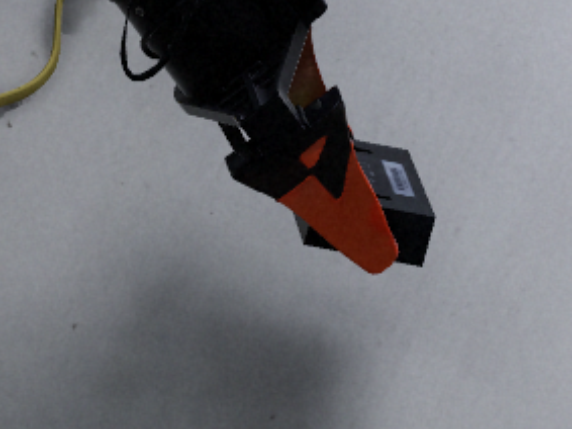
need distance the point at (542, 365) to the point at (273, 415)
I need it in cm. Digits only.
12
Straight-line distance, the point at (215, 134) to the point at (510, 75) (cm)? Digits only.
14
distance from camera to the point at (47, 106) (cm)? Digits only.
209
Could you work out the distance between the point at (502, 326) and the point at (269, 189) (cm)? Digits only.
18
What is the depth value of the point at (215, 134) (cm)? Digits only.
208
